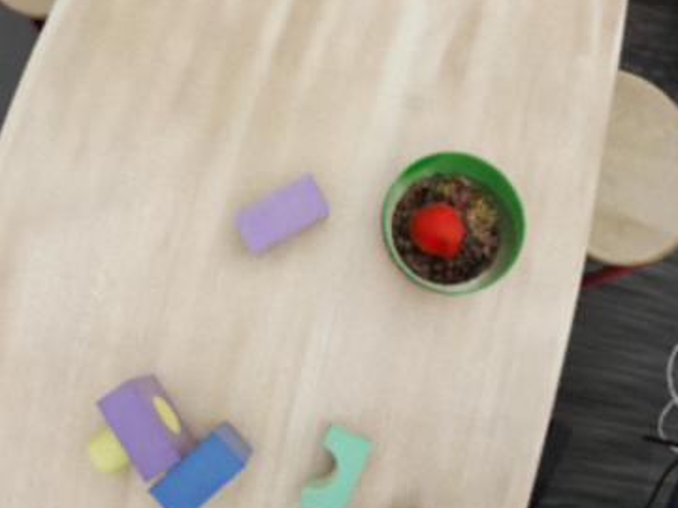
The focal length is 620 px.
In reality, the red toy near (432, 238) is 1.7 inches wide.
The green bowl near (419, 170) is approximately 4.7 inches in width.
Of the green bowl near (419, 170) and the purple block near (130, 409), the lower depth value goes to the purple block.
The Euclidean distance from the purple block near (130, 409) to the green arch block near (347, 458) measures 7.2 inches.
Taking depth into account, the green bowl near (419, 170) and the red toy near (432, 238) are 2.5 inches apart.
